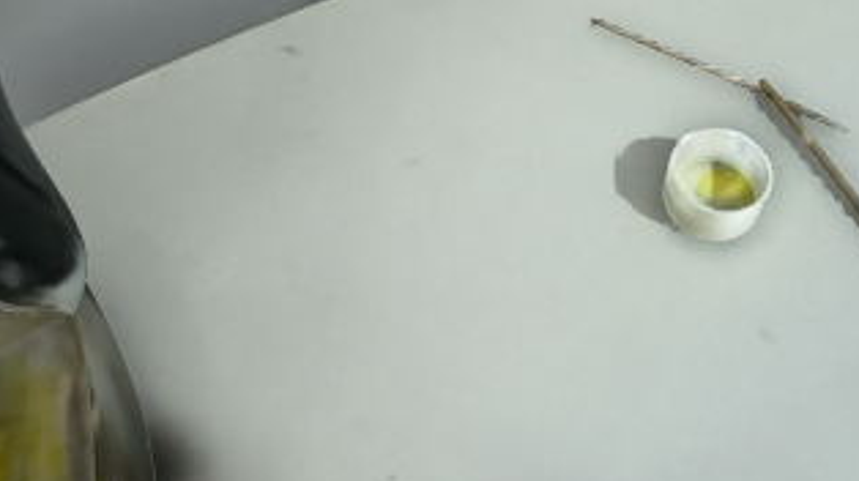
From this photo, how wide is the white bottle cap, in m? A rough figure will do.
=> approx. 0.03 m
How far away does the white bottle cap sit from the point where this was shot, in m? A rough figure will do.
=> approx. 0.25 m
